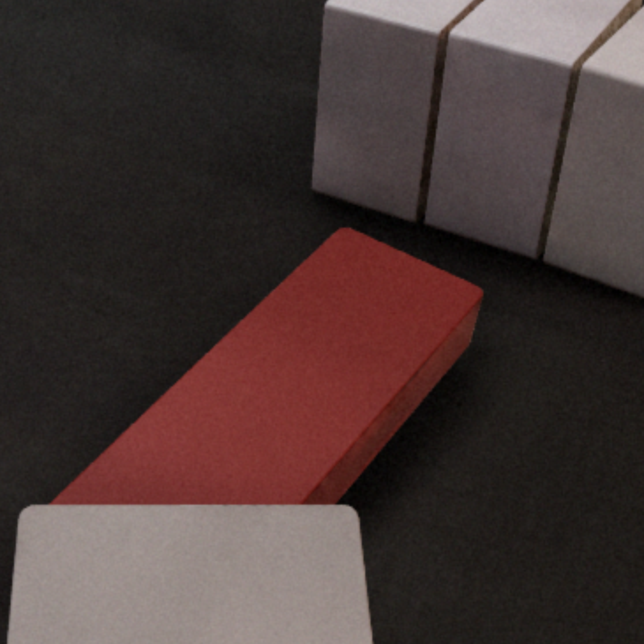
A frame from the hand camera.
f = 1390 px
<question>Need depth of the sushi slice at (613, 196) from the camera. Use centimeters.</question>
<answer>22.7 cm</answer>
<question>Quick check: how far is the sushi slice at (613, 196) from the point at (274, 0) (centimeters)?</question>
<answer>12.4 cm</answer>
<question>Which one's nearer, the point at (477, 632) or the point at (457, 399)?</question>
<answer>the point at (477, 632)</answer>
<question>Distance of the point at (134, 599) from camera < 7.5 cm?</question>
<answer>no</answer>
<question>Depth to the point at (274, 0), please. Use centimeters.</question>
<answer>32.3 cm</answer>
<question>What margin of depth does the point at (288, 209) have over the point at (606, 496) (centimeters)?</question>
<answer>5.5 cm</answer>
<question>Along the viewing direction, how far away is the point at (22, 576) (centimeters)?</question>
<answer>13.5 cm</answer>
<question>Distance, the point at (22, 576) to the point at (288, 209) (centimeters)?</question>
<answer>12.8 cm</answer>
